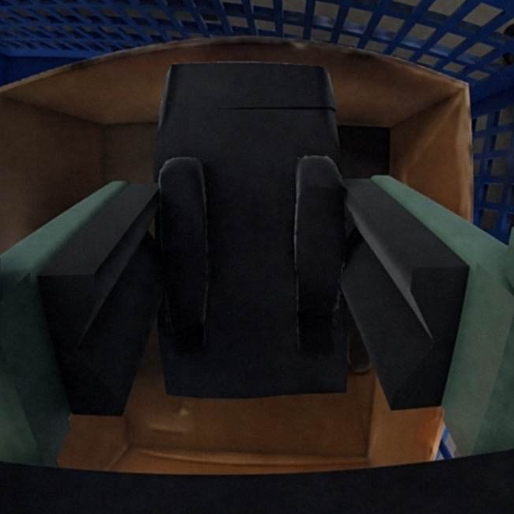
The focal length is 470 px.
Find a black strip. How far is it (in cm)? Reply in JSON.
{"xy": [231, 210], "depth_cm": 9.8}
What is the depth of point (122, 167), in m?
0.476
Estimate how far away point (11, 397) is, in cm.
4.5
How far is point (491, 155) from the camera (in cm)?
47.3
